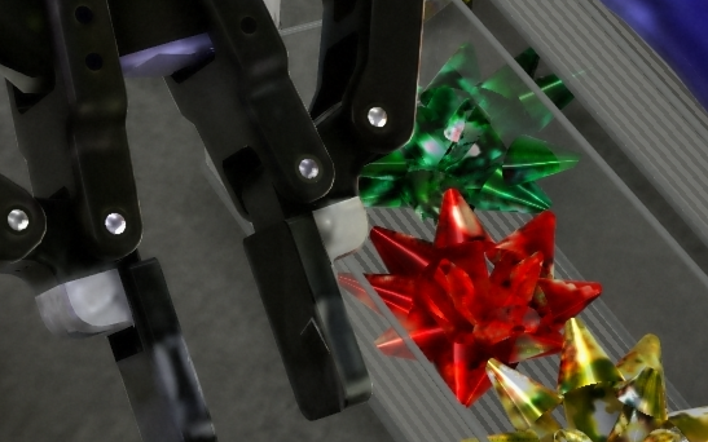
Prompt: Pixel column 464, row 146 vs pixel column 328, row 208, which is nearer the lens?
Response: Pixel column 328, row 208

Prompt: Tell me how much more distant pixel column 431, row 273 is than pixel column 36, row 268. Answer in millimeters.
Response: About 173 millimeters

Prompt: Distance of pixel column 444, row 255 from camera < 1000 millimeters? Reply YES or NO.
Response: YES

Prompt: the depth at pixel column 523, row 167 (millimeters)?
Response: About 766 millimeters

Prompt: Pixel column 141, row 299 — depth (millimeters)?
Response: About 572 millimeters

